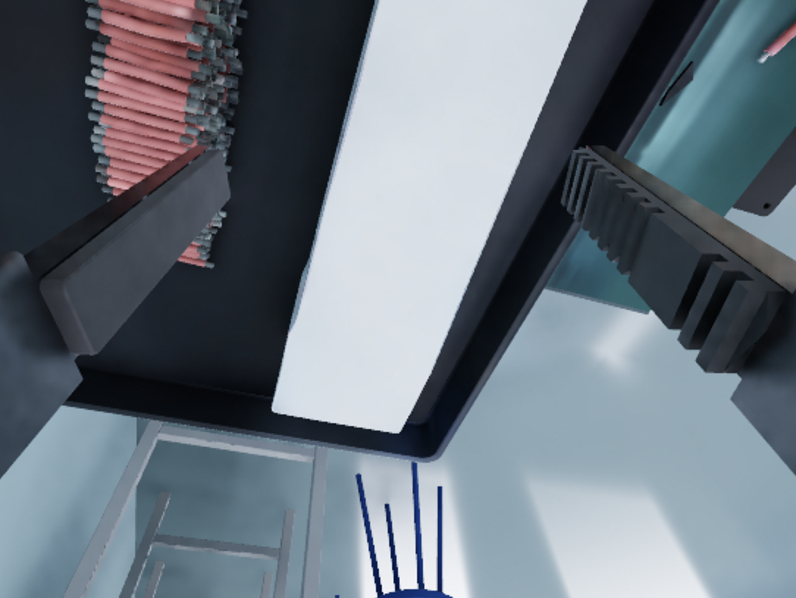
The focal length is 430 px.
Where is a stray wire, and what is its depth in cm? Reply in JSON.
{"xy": [782, 41], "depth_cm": 21.9}
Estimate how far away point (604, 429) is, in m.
1.551
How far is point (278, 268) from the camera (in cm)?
24.8
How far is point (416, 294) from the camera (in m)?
0.190
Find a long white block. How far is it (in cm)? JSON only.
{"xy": [357, 351], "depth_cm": 20.7}
